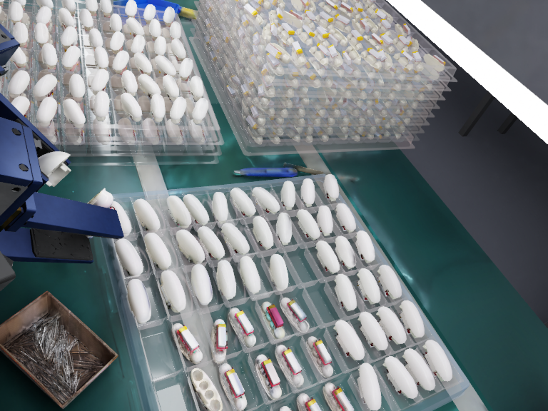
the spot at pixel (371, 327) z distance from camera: 25.3 inches
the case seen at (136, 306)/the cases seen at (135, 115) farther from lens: the cases
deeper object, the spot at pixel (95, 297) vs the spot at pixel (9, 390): the spot at pixel (95, 297)
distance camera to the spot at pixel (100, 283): 24.2 inches
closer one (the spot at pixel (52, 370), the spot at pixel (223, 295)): the spot at pixel (52, 370)
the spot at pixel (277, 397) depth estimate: 22.1 inches
